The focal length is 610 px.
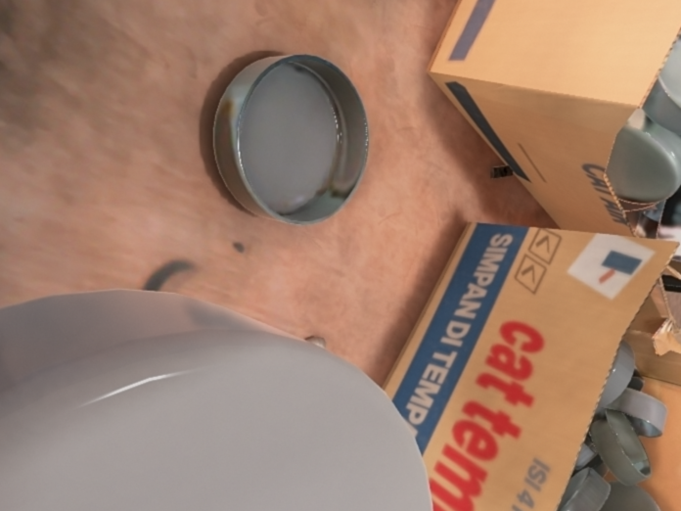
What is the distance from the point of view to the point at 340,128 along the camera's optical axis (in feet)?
1.592

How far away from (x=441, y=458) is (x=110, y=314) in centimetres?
45.7

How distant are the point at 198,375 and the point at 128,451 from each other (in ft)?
0.039

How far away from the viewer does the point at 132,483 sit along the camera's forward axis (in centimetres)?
7.6

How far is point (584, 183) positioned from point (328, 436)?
494 millimetres

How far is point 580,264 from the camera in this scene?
1.708 feet

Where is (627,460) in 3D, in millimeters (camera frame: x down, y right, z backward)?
(239, 334, -684)

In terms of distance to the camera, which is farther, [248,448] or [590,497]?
[590,497]

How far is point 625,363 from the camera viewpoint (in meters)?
0.656

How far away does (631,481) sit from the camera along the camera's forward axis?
2.291ft

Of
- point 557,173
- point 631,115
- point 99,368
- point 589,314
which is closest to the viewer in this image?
point 99,368

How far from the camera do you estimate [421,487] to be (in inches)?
4.59

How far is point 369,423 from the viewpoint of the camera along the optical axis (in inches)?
4.07

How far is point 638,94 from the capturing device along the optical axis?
1.423ft

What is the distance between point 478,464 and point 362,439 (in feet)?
1.361

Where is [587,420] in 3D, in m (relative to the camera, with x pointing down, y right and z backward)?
(0.125, 0.187, -0.448)

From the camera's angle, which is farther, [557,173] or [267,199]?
[557,173]
